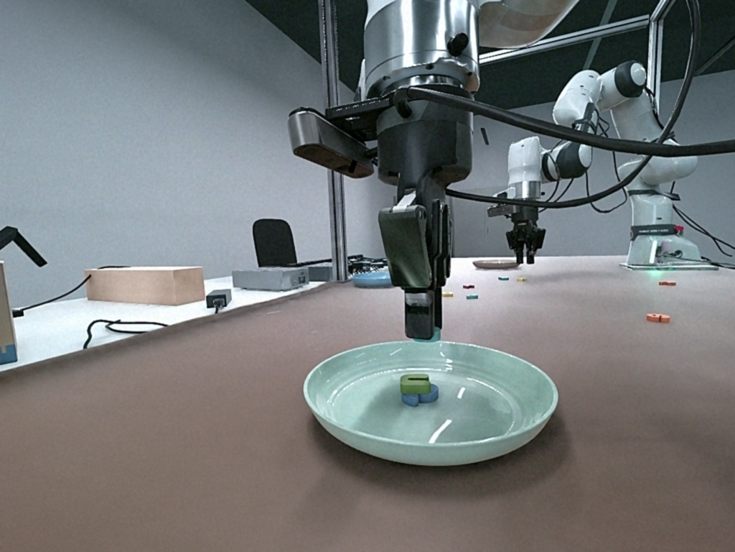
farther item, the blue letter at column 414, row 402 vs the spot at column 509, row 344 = The spot at column 509, row 344
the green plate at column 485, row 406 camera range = 27.8 centimetres
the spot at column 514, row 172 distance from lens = 99.1 centimetres
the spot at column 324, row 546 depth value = 16.4 centimetres
